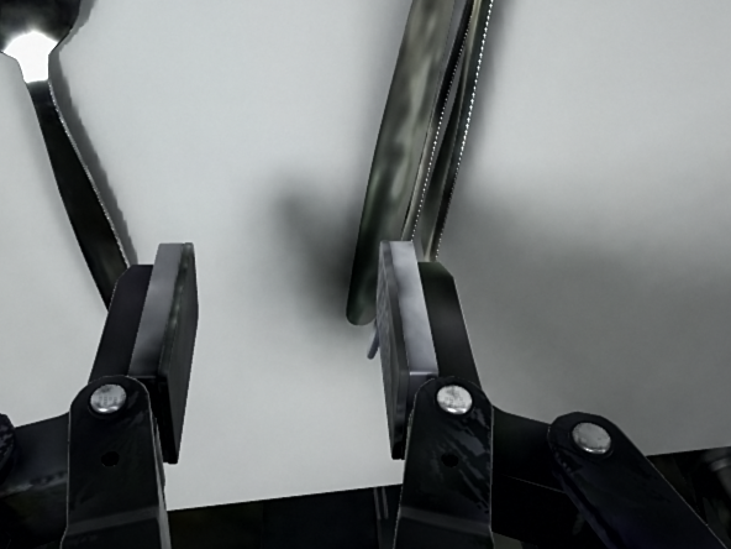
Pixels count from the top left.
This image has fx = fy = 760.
From the lens, the spot at pixel (300, 531) is about 46.6 cm away.
Laterally, the spot at pixel (300, 531) lies away from the gripper tips by 0.3 cm right.
